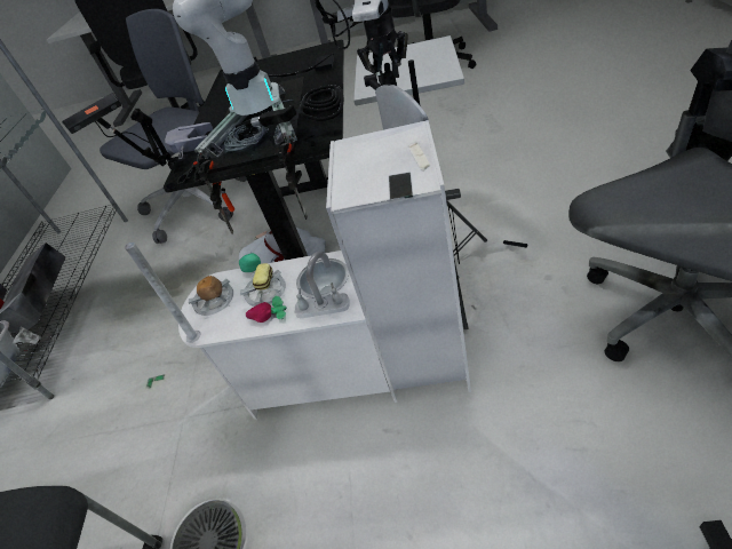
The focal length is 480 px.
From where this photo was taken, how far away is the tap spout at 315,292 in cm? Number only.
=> 130
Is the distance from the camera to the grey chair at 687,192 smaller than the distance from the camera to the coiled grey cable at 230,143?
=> Yes.
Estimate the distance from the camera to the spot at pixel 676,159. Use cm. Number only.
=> 145
